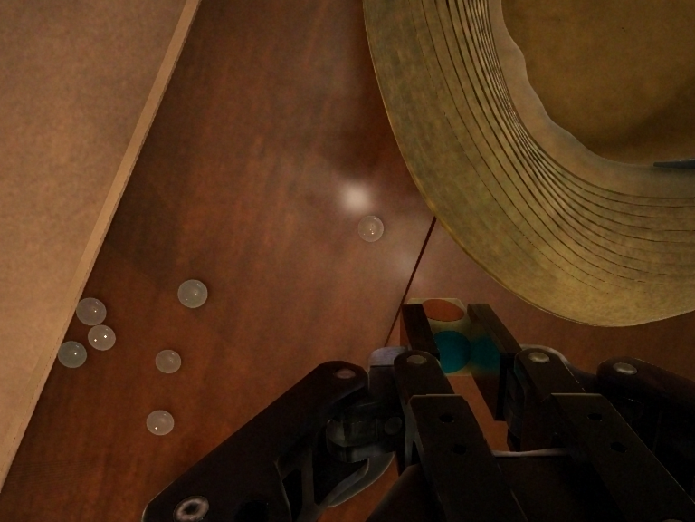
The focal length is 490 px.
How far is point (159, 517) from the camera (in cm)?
7.6
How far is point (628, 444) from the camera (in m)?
0.084
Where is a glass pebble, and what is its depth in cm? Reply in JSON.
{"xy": [74, 354], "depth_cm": 33.6}
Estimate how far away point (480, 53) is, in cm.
17.7
